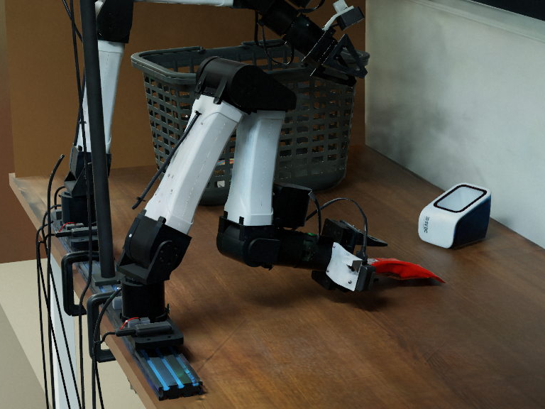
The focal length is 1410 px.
The 3D distance between the spot at 201,277 and the spot at 346,350 comes to 40 cm.
By my estimate, the spot at 500,152 is 261 cm from the camera.
Comparing the spot at 468,30 and the black cable located at 86,164, the more distant object is the spot at 468,30.
Relative to the camera, the red snack bag located at 388,265 sits at a depth of 226 cm.
Relative to the camera, the spot at 517,364 sits at a depth of 198 cm.
Comparing how far the white barcode scanner located at 472,204 and the spot at 119,99 are from the camera, the nearer is the white barcode scanner located at 472,204.
From the viewpoint of this photo, the spot at 137,256 is 202 cm away.
From the camera's viewpoint, the farther of the spot at 201,277 and the spot at 346,350 is the spot at 201,277.
